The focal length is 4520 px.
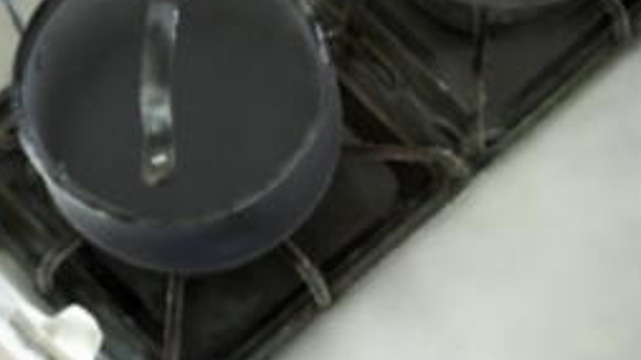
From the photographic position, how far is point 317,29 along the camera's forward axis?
2.350 metres

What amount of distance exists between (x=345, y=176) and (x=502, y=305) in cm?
12.5

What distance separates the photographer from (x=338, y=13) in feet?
8.159

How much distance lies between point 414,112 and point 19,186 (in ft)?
0.729

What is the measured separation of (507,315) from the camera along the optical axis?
2411 mm

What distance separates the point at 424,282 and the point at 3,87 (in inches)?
10.37

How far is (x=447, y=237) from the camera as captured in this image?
7.981ft

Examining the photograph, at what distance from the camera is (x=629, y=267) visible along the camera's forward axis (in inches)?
95.12

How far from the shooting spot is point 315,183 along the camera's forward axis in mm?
2367

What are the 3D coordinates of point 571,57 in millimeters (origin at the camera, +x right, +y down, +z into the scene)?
(138, -68, 2489)

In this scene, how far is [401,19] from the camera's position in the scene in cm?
251.2

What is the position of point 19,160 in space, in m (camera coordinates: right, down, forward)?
(-0.166, -0.010, 2.495)

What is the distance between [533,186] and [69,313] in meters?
0.355

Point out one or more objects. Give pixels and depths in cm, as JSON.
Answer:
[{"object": "saucepan lid", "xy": [234, 90], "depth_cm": 233.4}, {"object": "dark saucepan", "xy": [310, 176], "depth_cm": 235.5}, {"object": "oven knob", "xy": [79, 348], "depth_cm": 219.5}]

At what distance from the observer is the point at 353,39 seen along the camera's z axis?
8.141 ft
